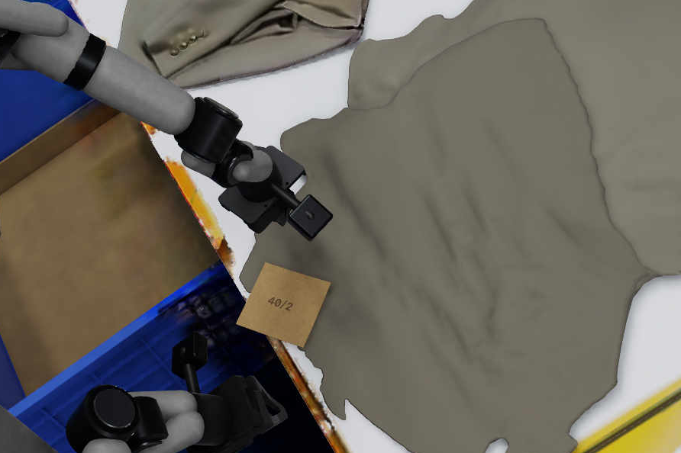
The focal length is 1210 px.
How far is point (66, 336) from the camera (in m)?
2.59
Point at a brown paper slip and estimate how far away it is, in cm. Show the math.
Position in the image: (268, 309)
Edges: (270, 336), (295, 271)
Apparent span = √((295 - 270)² + (336 - 271)²) = 70 px
True span ≈ 9.5 cm
Depth = focal length · true span / apparent span = 1210 · 9.5 / 70 = 164.2 cm
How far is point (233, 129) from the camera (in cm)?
137.3
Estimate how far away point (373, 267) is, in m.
1.58
